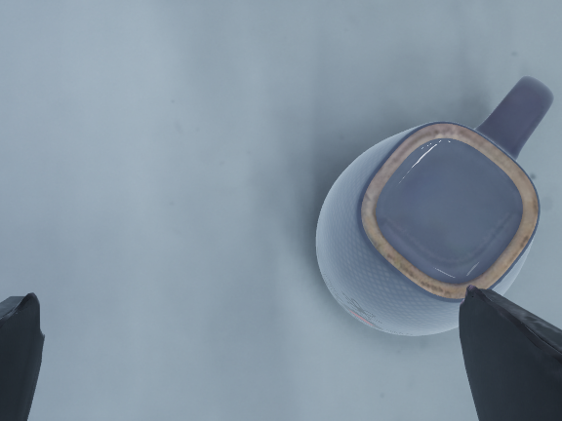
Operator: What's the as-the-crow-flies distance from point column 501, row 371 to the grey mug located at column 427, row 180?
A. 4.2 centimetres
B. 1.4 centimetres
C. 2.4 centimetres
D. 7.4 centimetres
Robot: D
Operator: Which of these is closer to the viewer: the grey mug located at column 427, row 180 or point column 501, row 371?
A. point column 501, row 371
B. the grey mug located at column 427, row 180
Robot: A
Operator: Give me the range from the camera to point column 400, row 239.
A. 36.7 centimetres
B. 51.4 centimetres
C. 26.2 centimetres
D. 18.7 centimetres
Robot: D
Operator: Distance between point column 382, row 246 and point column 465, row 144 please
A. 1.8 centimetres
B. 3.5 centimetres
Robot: B
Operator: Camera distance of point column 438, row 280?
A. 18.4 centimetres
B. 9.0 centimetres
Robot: A
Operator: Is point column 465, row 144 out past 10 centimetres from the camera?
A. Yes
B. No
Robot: A
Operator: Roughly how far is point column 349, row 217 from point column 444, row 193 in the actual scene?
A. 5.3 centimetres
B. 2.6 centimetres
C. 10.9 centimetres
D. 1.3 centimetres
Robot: B
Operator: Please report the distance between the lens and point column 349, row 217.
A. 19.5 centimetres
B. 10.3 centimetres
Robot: A
